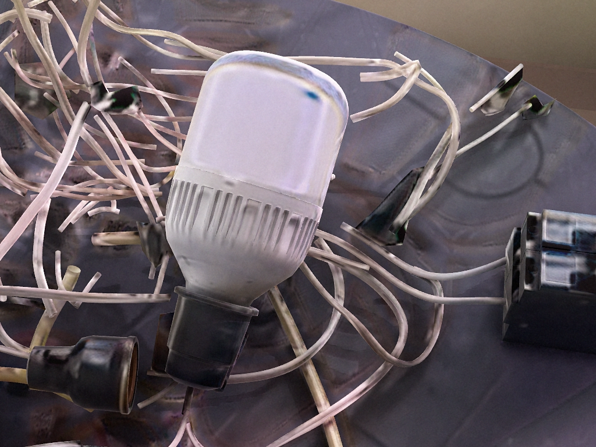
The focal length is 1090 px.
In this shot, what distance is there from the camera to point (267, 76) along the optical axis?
55.7cm

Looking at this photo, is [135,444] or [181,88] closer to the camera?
[135,444]

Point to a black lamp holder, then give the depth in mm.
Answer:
[74,369], 567 mm

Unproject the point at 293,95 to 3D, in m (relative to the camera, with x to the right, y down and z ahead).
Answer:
(-0.003, -0.066, 0.556)

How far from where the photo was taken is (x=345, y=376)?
637 millimetres

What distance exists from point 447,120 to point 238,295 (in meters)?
0.242

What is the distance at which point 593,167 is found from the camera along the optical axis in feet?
2.394

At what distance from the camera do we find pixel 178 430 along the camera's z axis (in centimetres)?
58.7

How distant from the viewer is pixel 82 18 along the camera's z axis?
78.3 cm

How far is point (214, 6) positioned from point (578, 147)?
27.8cm

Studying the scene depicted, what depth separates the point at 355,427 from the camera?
620 mm

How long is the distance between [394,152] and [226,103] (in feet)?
0.644

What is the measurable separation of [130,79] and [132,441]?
0.265 meters

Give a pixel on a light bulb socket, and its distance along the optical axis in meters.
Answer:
(211,347), 0.573 meters

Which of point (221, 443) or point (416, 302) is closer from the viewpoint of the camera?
point (221, 443)

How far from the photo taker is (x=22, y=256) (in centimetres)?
67.1

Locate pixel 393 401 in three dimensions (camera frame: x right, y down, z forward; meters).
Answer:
(0.055, 0.103, 0.629)

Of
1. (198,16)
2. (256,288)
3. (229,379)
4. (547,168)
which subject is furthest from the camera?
(198,16)

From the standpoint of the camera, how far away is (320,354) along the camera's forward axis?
64.4 centimetres
